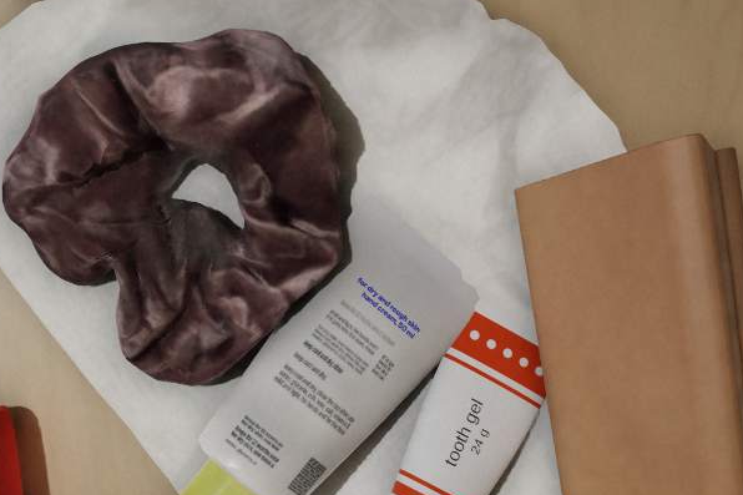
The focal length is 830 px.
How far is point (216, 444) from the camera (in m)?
0.239
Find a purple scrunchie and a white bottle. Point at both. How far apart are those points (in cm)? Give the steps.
Purple scrunchie: at (65, 165), depth ≈ 24.0 cm
White bottle: at (318, 413), depth ≈ 24.2 cm
Offset across the image ≈ 10.3 cm
Depth offset = 24.2 − 24.0 = 0.2 cm
Straight-line distance = √(offset across the image² + depth offset²) = √(10.3² + 0.2²) = 10.3 cm
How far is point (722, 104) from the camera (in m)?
0.263
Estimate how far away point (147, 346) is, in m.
0.252
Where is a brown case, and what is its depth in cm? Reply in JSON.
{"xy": [662, 222], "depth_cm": 20.4}
